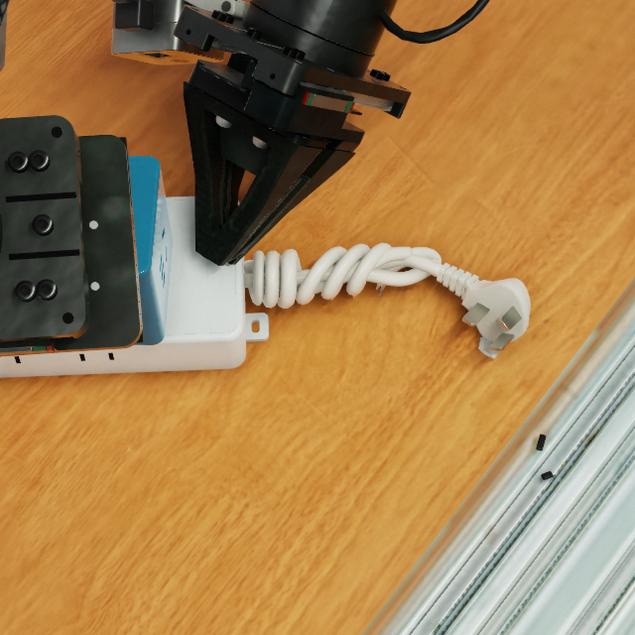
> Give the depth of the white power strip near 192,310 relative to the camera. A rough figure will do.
It's about 71 cm away.
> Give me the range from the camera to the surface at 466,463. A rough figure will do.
About 70 cm.
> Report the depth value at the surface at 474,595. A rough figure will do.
The depth is 67 cm.
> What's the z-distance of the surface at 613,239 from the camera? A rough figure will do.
Roughly 76 cm from the viewpoint.
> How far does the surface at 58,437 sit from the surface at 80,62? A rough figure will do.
Just about 21 cm.
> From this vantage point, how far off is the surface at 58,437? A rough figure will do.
Approximately 71 cm.
